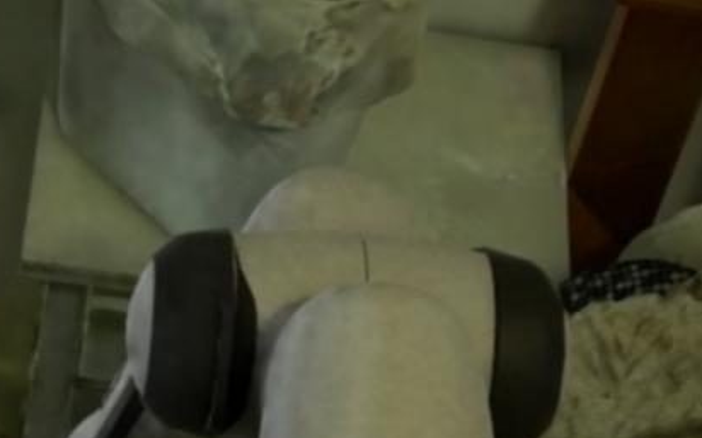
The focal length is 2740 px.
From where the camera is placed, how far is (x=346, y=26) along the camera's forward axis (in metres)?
1.770

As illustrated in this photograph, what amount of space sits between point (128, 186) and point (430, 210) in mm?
228

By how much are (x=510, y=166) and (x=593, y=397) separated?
0.278 meters

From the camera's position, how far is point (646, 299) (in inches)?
74.86

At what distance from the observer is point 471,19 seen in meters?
2.177

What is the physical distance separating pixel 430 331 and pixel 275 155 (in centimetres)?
65.2

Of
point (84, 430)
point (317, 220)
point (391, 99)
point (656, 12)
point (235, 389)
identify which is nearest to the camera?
point (235, 389)

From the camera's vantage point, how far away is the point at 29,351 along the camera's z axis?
8.224 feet

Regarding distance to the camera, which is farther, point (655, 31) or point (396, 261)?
point (655, 31)

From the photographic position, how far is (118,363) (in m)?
2.005

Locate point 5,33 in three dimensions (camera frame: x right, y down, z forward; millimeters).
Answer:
(-280, -151, 2219)

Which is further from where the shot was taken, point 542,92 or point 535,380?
point 542,92

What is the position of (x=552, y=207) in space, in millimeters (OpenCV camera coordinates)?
(152, -9, 2069)

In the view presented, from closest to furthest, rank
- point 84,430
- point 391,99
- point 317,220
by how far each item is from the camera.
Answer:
point 317,220 → point 84,430 → point 391,99

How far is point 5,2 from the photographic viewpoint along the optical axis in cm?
219.4

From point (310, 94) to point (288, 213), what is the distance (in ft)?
1.252

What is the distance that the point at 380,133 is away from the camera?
208.8 cm

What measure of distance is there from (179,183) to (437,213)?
21.6 centimetres

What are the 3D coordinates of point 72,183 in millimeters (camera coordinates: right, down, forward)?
(-203, -26, 1994)

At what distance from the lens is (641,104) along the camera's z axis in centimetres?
201.8

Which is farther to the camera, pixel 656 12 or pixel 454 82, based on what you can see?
pixel 454 82

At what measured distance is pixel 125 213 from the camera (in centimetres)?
198.3

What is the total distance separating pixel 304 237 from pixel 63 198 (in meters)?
0.670
